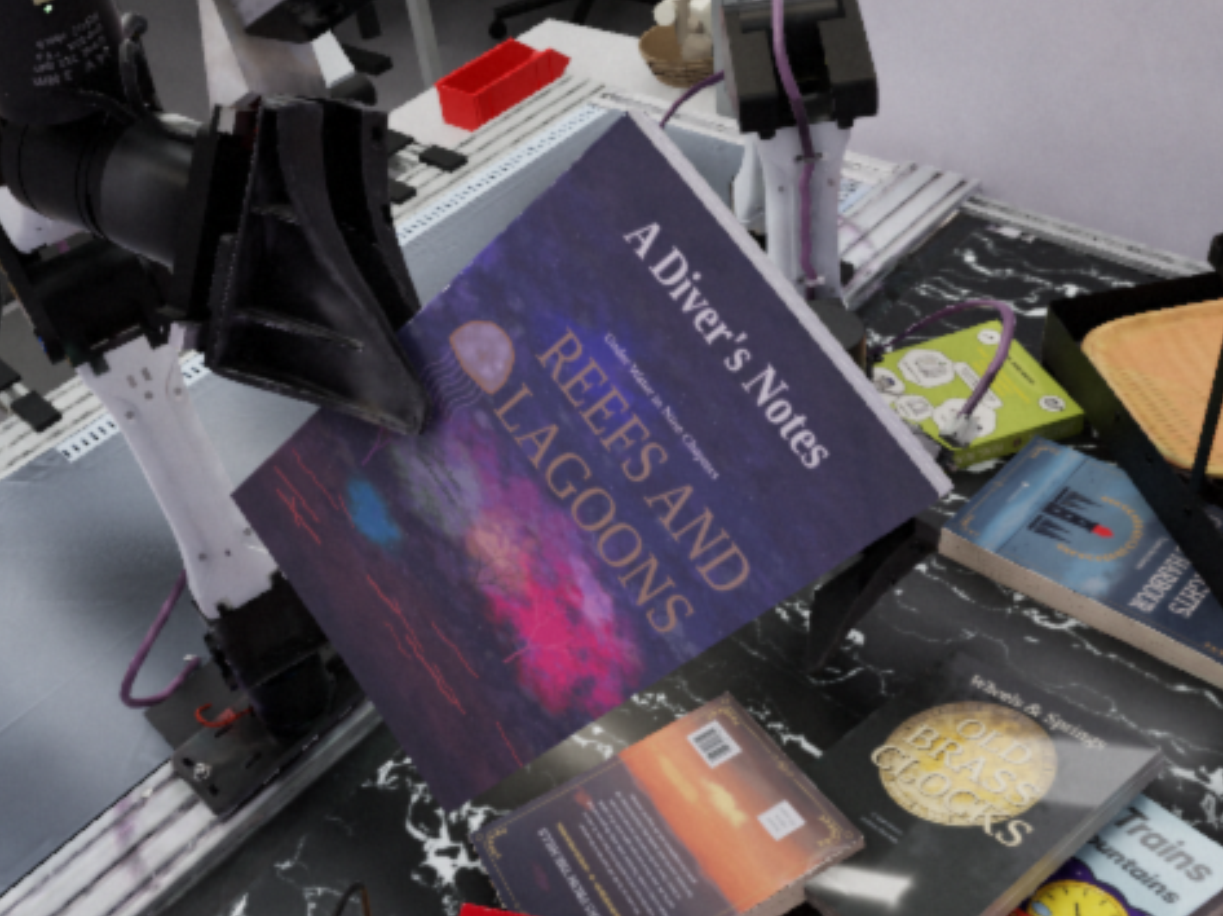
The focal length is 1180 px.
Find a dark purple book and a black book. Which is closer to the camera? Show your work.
Dark purple book: pixel (588, 467), depth ≈ 39.6 cm
Black book: pixel (955, 813), depth ≈ 72.0 cm
Compare the depths: 39.6 < 72.0
Closer to the camera: dark purple book
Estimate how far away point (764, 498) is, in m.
0.368
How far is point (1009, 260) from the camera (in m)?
1.183
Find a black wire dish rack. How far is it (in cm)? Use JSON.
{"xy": [1211, 549], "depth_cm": 81.8}
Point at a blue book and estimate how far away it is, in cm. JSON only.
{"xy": [1126, 562], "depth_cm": 85.9}
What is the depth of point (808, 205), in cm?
83.2
